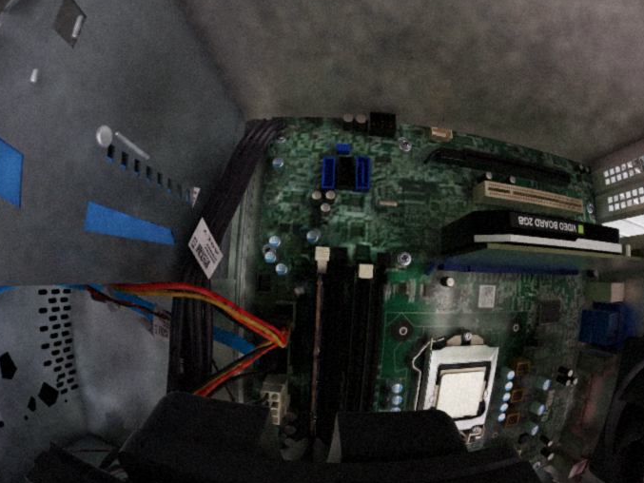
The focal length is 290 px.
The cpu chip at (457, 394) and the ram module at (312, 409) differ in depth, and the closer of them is the ram module.
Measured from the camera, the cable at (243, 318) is 108 millimeters away.
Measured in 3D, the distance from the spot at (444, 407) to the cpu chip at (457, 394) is 10 millimeters.
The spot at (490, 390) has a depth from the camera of 132 millimeters.
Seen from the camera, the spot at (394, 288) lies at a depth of 147 millimeters.
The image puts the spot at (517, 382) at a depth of 138 millimeters.
